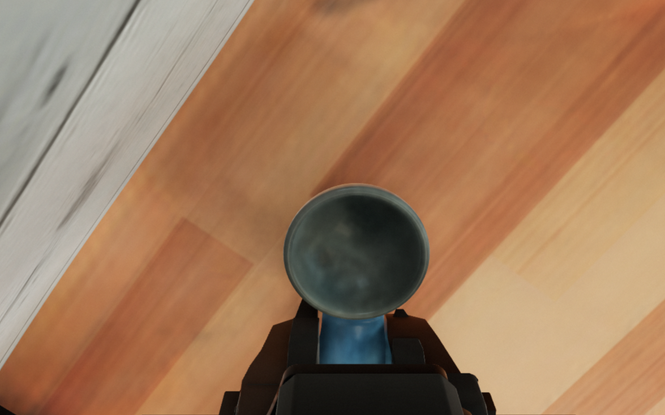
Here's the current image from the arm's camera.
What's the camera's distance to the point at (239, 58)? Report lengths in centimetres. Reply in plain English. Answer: Measured from the camera, the point at (239, 58) is 18.3 centimeters away.
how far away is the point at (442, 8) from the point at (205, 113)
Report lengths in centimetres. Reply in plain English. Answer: In the real scene, the point at (205, 113) and the point at (442, 8) are separated by 7.7 centimeters, point to point.
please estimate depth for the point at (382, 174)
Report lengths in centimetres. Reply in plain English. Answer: The depth of the point at (382, 174) is 19.5 centimeters.
